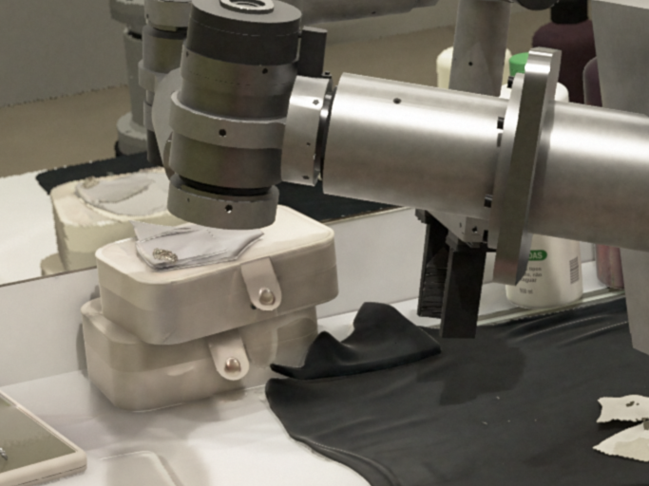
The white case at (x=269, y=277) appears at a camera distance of three hundred thirteen centimetres.
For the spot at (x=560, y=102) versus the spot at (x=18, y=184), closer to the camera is the spot at (x=560, y=102).
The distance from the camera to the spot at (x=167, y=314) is three hundred eleven centimetres.
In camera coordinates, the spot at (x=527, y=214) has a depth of two hundred forty-nine centimetres.
